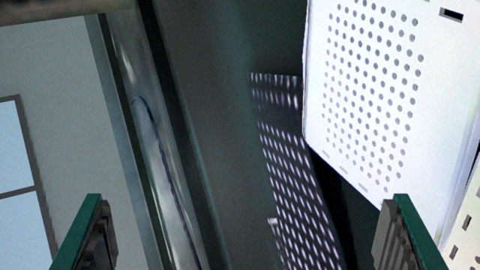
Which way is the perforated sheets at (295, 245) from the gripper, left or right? Right.
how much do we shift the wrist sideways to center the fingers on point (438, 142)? 78 mm to the right.
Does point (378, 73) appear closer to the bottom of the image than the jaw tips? No.
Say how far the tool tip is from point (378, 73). 107 mm.
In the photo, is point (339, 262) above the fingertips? No.
